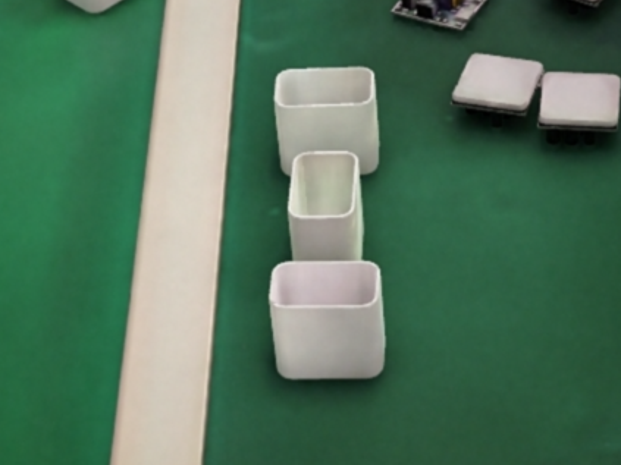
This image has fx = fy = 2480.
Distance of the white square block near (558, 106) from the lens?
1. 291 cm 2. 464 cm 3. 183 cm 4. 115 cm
4
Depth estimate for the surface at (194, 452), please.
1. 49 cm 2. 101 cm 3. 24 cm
2
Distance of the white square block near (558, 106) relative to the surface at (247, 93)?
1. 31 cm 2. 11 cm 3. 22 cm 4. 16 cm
4
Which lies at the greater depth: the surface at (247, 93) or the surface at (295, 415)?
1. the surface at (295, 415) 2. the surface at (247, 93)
2
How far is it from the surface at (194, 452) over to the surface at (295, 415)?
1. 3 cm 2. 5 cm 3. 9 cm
2
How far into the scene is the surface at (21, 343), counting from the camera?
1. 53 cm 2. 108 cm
2
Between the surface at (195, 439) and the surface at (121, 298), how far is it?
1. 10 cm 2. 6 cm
1
